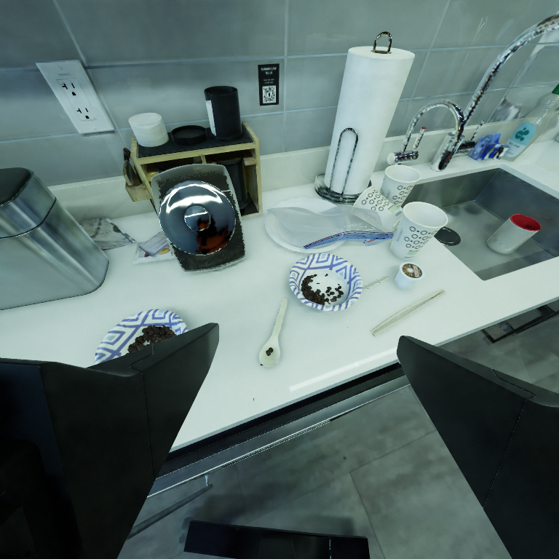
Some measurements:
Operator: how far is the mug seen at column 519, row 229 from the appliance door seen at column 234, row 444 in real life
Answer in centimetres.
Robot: about 102.5 centimetres
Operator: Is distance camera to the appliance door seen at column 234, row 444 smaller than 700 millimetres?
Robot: yes
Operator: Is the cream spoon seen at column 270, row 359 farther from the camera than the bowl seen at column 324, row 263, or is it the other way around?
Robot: the bowl
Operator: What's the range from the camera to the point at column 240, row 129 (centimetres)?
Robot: about 50.5 centimetres
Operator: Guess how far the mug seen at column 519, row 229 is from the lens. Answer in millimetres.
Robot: about 730 millimetres
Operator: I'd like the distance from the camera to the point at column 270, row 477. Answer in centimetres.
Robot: about 95.4 centimetres
